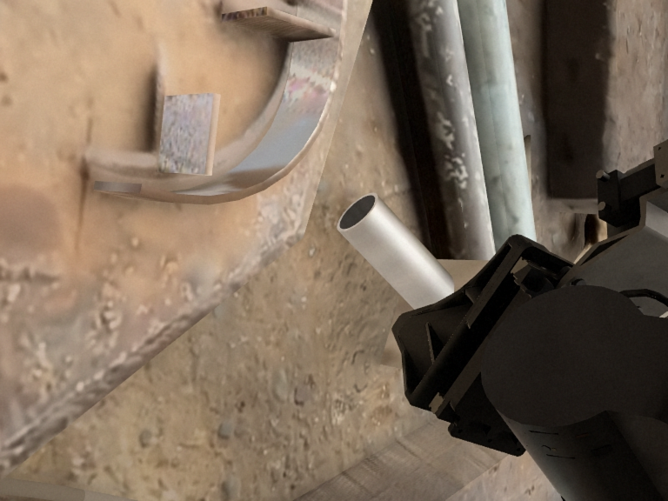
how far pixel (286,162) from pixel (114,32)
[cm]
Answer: Somewhere around 7.4 centimeters.
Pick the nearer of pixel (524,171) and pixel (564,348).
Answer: Pixel (564,348) is the nearer one.
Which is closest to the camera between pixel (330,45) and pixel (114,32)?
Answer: I'd say pixel (114,32).
